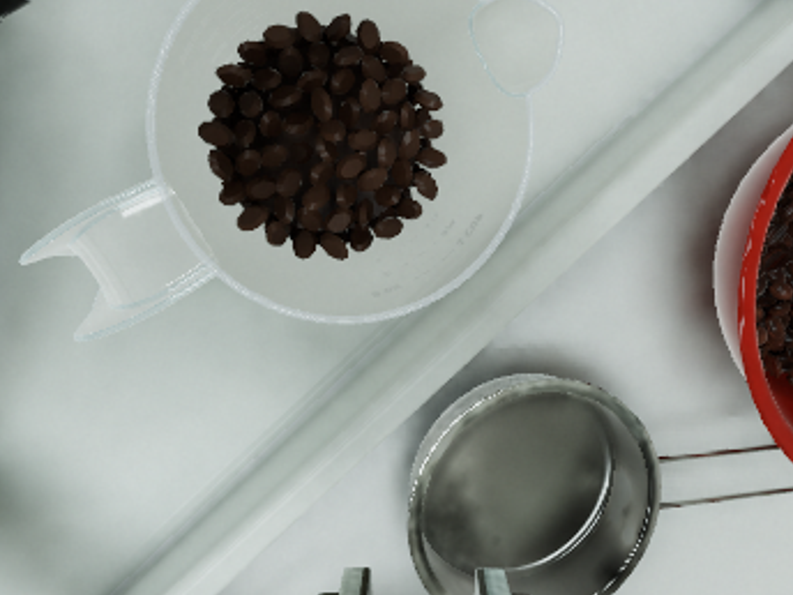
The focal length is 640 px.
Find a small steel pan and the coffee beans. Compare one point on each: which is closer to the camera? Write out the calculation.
Small steel pan: pixel (591, 515), depth ≈ 26.4 cm
Coffee beans: pixel (287, 155), depth ≈ 18.9 cm
Compare the depths: 18.9 < 26.4
Closer to the camera: coffee beans
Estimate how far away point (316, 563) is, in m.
0.242
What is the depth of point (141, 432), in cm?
21.9
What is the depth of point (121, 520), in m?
0.221
